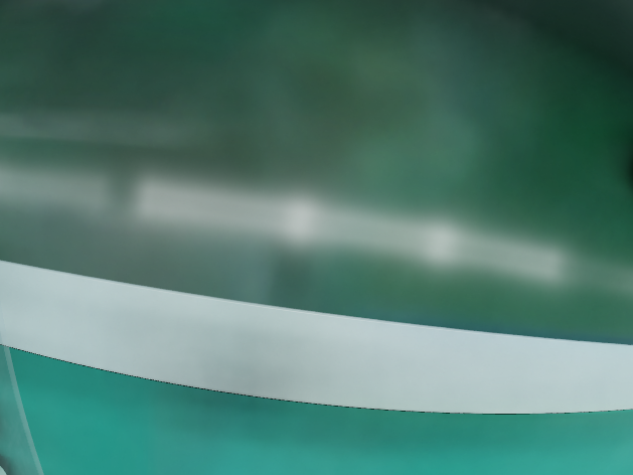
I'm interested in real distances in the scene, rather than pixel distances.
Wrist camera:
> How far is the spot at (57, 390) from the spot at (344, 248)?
about 145 millimeters
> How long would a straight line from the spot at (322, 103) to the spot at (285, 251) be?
about 57 millimeters
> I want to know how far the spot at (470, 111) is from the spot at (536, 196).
about 48 millimeters
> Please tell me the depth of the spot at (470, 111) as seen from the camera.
about 157 millimeters
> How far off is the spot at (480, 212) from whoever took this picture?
about 165 millimeters
